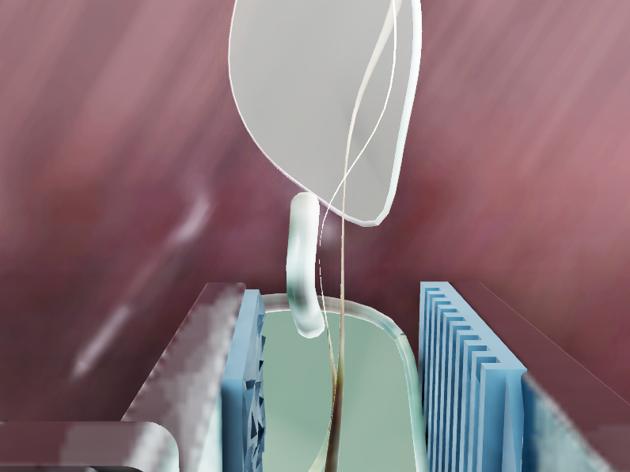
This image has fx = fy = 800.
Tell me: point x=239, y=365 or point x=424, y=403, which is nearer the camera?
point x=239, y=365
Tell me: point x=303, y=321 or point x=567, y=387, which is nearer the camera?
point x=567, y=387
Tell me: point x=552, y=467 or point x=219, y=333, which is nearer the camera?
point x=552, y=467
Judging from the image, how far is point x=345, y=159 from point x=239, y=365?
4.6 cm
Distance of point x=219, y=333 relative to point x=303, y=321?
2.2 cm
